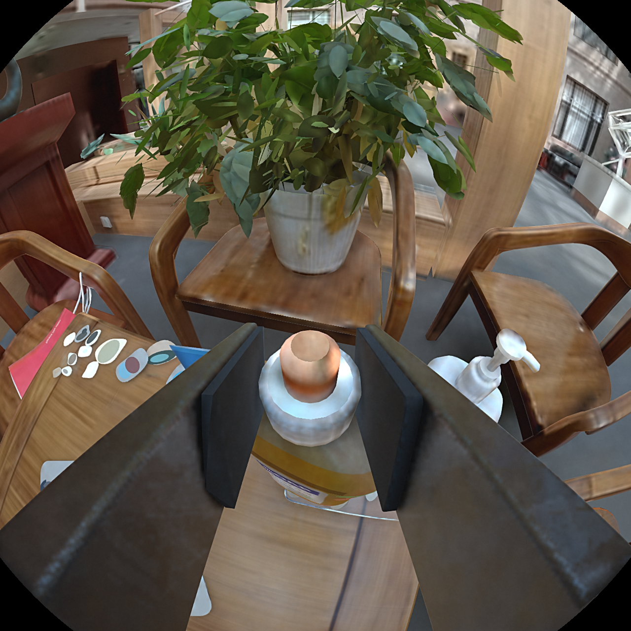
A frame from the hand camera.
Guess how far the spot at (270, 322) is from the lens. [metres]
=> 0.727 metres or so.
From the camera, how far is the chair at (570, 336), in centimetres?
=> About 62.8 centimetres from the camera.
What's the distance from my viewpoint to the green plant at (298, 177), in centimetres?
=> 43.8 centimetres, roughly.
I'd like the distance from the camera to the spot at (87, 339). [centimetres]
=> Roughly 37.9 centimetres from the viewpoint.
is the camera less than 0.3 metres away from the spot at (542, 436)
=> Nope.
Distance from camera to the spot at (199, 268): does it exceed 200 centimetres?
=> Nope.
